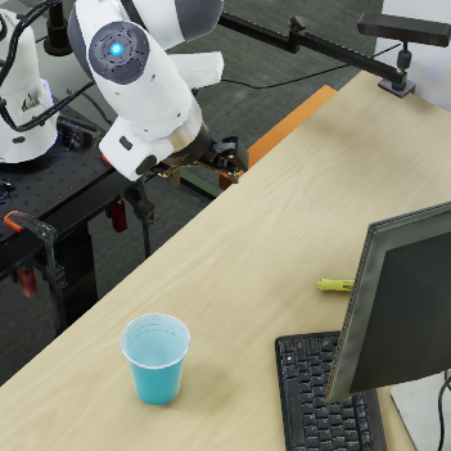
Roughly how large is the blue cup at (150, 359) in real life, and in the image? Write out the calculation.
Actual span: about 13.2 cm
Edge pixels: (140, 399), (162, 313)
Span in pixels = sqrt((162 - 140)^2 + (399 - 313)^2) = 89 px
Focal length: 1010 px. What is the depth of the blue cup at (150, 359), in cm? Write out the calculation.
Distance from the camera = focal length * actual span / span in pixels = 1010 * 13.2 / 89 = 149.8 cm
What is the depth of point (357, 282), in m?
1.103
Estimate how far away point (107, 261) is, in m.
2.638
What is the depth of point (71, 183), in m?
1.725
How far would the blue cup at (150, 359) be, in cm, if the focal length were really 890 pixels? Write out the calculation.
Distance from the camera = focal length * actual span / span in pixels = 890 * 13.2 / 89 = 132.0 cm
